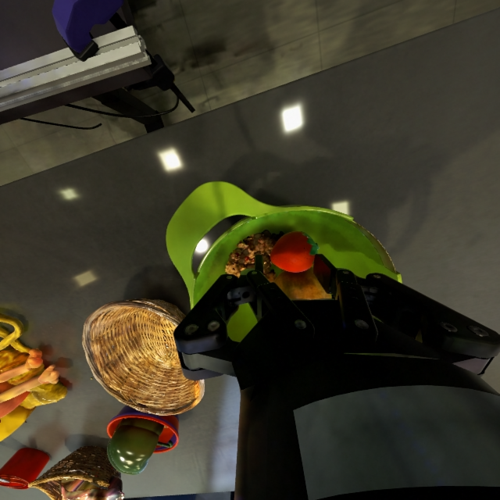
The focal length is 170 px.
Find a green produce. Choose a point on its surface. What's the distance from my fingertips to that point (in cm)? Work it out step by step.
Where the fingertips would meet: at (288, 261), depth: about 17.1 cm
Green produce: at (131, 458), depth: about 28.4 cm
Ahead = object depth - fingertip depth = 28.4 - 17.1 = 11.3 cm
Right of the fingertips: about -24.2 cm
Down from the fingertips: about 34.5 cm
Distance = sqrt(ahead^2 + right^2 + down^2) = sqrt(11.3^2 + (-24.2)^2 + 34.5^2) = 43.6 cm
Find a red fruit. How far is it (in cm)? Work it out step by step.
Location: (288, 252)
Edge pixels: (285, 270), (304, 232)
Size in the image = sqrt((304 - 285)^2 + (270 - 232)^2) = 42 px
Actual size: about 4.5 cm
Distance = focal length * actual size / size in the image = 170 * 4.5 / 42 = 18.2 cm
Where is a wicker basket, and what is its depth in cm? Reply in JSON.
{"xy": [167, 380], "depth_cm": 29.8}
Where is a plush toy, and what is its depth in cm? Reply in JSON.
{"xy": [11, 394], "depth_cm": 27.8}
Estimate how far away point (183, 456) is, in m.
0.457
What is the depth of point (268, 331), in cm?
7.6
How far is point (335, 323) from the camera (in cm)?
7.9
